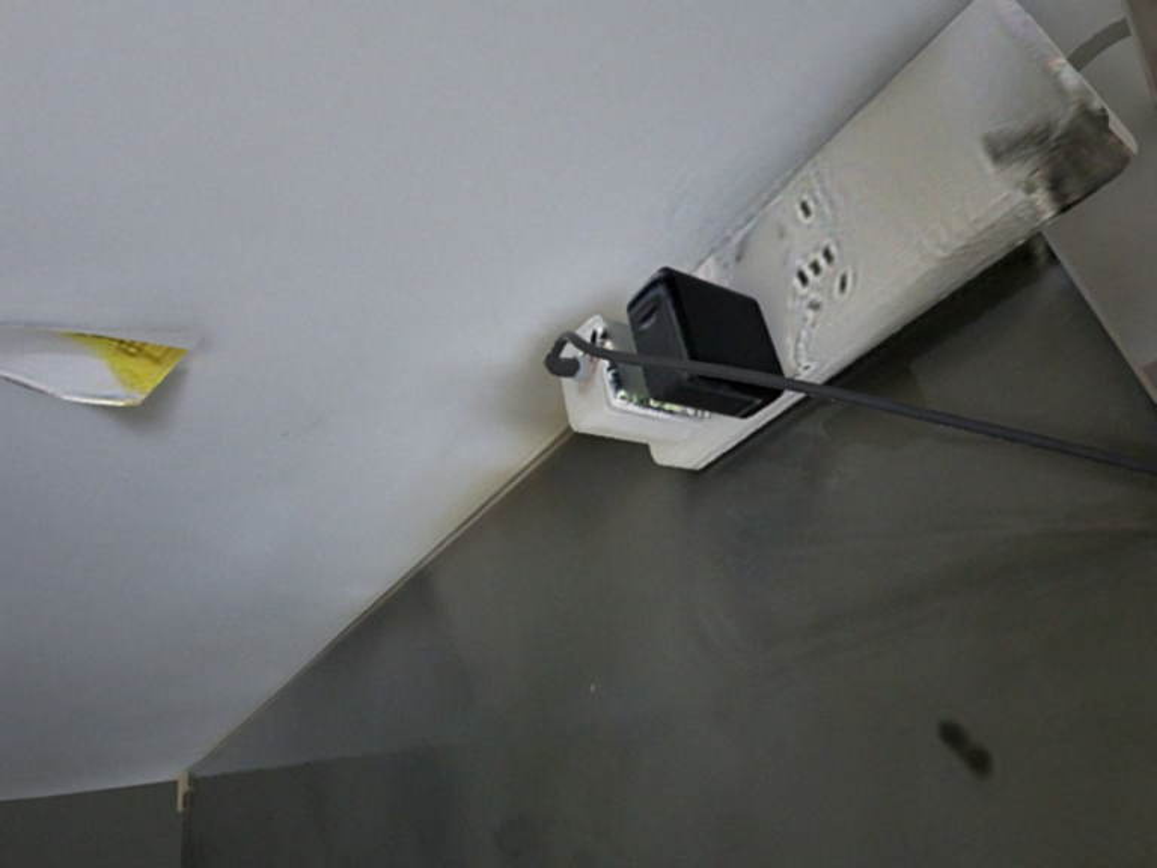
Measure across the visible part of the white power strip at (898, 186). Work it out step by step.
True size: about 7.6 cm
Edges: (843, 127), (979, 273)
Size in pixels = sqrt((979 - 843)^2 + (273 - 127)^2) = 200 px
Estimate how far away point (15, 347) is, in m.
0.30
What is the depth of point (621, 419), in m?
0.30
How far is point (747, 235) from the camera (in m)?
0.32
